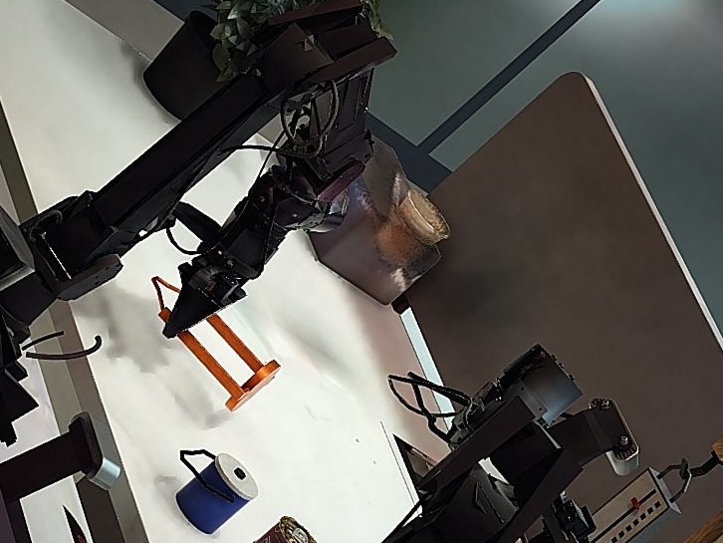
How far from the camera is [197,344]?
409.6 cm

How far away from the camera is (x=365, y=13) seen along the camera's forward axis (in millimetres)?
4573

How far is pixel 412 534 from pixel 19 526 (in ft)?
1.335

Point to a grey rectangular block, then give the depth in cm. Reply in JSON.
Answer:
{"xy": [627, 513], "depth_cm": 384.6}

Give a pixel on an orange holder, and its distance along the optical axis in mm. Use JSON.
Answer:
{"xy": [254, 382], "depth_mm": 4109}

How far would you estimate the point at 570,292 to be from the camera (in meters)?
4.641

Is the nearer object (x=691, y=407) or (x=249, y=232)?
(x=249, y=232)

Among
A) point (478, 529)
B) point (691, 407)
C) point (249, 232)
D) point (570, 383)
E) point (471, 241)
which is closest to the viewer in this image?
point (478, 529)

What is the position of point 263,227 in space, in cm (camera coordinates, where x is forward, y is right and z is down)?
(403.8, -9.6, -4.3)

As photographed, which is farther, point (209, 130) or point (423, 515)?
point (209, 130)

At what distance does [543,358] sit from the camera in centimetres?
364.3

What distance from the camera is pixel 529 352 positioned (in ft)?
12.004

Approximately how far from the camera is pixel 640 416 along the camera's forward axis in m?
4.478

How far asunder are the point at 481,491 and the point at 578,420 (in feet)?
1.367

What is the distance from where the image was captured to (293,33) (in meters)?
3.777

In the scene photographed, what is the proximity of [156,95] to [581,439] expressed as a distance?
1.116 meters

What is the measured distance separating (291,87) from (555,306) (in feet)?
3.100

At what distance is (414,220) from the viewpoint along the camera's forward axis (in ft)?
15.584

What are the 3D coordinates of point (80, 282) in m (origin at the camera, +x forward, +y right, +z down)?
(3.832, -0.260, 0.010)
